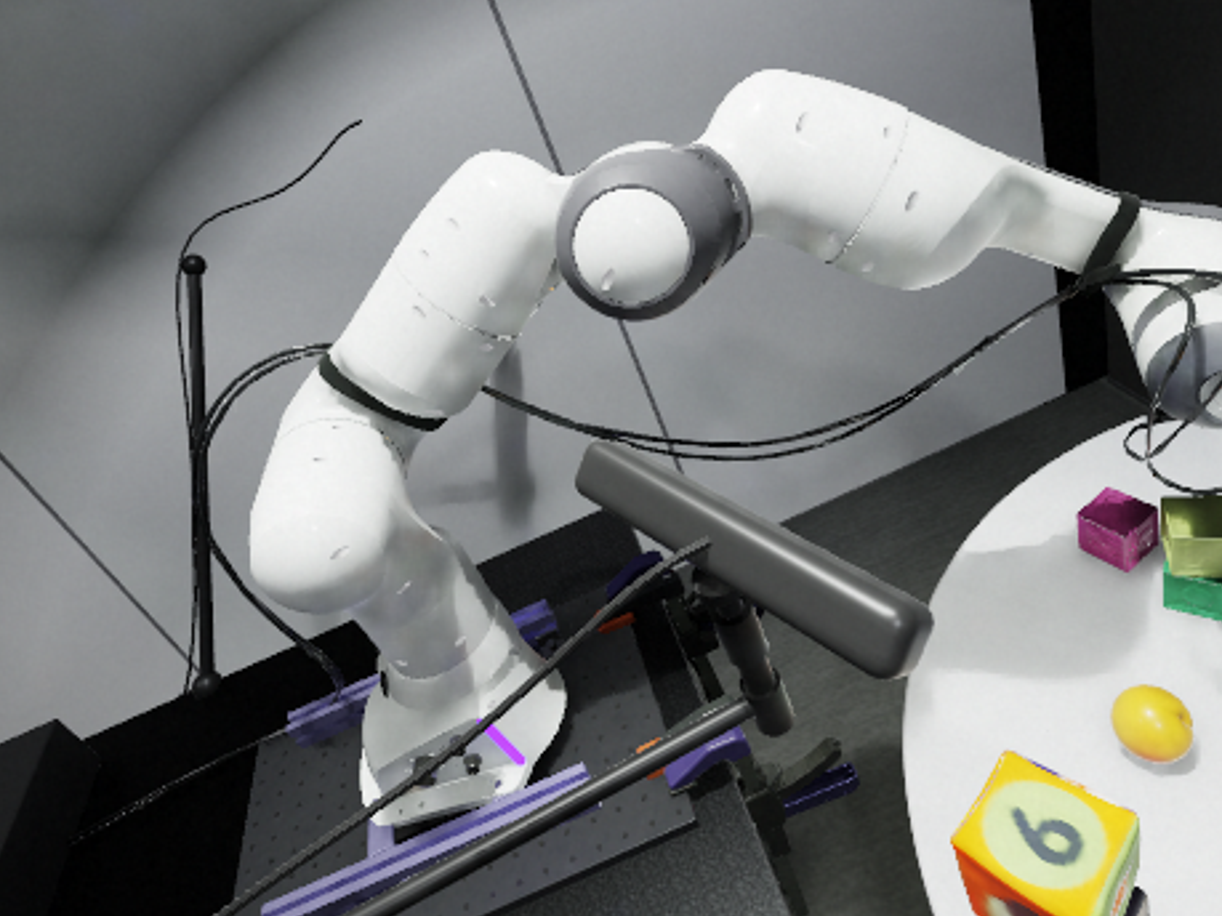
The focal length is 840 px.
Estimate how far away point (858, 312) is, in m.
1.881
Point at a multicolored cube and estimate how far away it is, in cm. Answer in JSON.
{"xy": [1060, 834], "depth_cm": 49.4}
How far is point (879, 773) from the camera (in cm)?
152.6
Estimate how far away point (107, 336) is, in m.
1.564
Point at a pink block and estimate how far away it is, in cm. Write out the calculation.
Position in the image: (1119, 520)
Opposite edges: (1081, 509), (1155, 546)
Apparent size = √((1155 - 1081)² + (546 - 509)²) = 83 px
Physical size ≈ 8.4 cm
Distance = focal length × physical size / apparent size = 840 × 8.4 / 83 = 85.0 cm
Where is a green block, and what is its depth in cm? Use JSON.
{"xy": [1210, 603], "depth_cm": 79.5}
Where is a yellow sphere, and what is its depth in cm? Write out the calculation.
Position in the image: (1162, 741)
Opposite edges: (1151, 685), (1151, 760)
Apparent size = 760 - 685 = 75 px
Physical size ≈ 6.0 cm
Distance = focal length × physical size / apparent size = 840 × 6.0 / 75 = 67.2 cm
